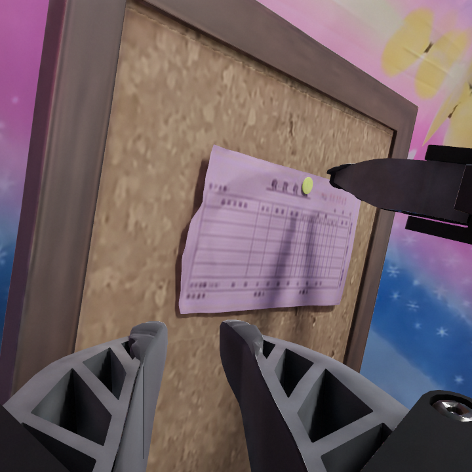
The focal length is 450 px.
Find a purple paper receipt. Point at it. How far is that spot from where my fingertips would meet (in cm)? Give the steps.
Where the fingertips would meet: at (194, 348), depth ≈ 12.3 cm
Purple paper receipt: at (263, 240), depth ≈ 26.1 cm
Ahead = object depth − fingertip depth = 26.1 − 12.3 = 13.8 cm
Right of the fingertips ≈ 4.1 cm
Down from the fingertips ≈ -2.8 cm
Straight-line distance = √(ahead² + right² + down²) = √(13.8² + 4.1² + (-2.8)²) = 14.7 cm
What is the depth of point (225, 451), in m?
0.280
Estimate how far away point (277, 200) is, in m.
0.264
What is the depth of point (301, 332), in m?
0.314
